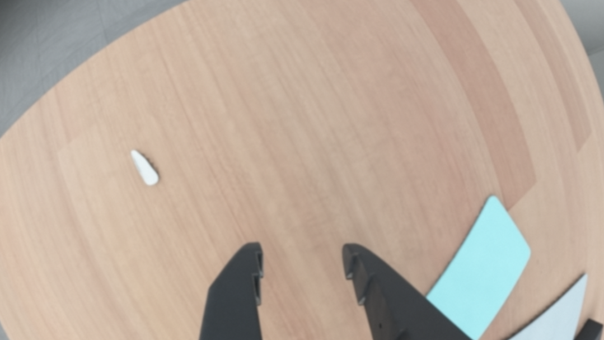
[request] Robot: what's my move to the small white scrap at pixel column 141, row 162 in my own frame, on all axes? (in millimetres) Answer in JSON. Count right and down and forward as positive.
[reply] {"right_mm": -70, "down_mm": -13, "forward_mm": 45}
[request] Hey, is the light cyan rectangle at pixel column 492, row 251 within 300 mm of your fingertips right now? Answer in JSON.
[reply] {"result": true}
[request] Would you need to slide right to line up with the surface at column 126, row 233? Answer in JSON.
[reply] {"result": false}
